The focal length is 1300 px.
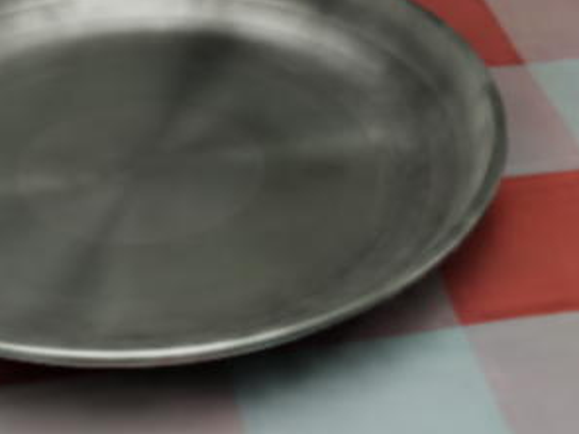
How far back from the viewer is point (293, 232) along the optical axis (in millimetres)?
237

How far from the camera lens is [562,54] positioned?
0.965 ft

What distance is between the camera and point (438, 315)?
0.223 meters

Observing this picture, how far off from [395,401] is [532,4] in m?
0.140

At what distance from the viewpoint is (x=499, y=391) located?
0.208 meters

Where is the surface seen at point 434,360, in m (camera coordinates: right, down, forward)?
(0.024, 0.024, 0.214)

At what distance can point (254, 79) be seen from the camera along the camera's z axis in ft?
0.917

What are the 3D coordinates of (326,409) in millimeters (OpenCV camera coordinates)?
(6, 30, 204)

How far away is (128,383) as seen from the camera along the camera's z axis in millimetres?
209

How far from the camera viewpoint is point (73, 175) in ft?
0.824

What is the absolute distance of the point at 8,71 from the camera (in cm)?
28.0

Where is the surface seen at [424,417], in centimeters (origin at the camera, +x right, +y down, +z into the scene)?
(2.1, 3.1, 20.3)

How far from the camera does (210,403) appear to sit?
20.5 centimetres

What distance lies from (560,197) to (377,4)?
6.2cm
